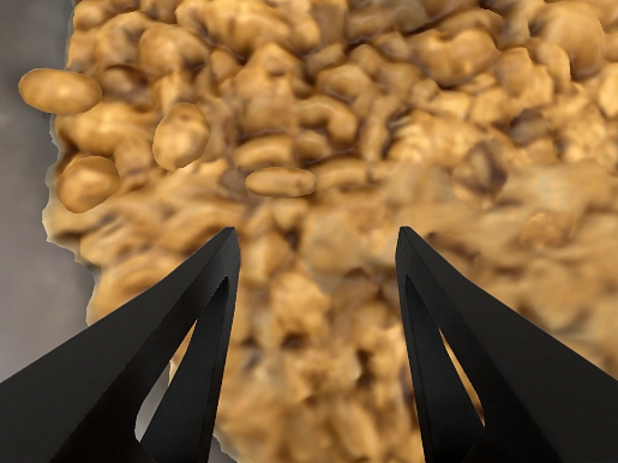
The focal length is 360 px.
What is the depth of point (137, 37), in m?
0.20
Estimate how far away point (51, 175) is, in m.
0.18
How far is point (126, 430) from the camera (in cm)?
5.4
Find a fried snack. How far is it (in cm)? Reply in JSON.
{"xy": [295, 176], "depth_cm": 17.5}
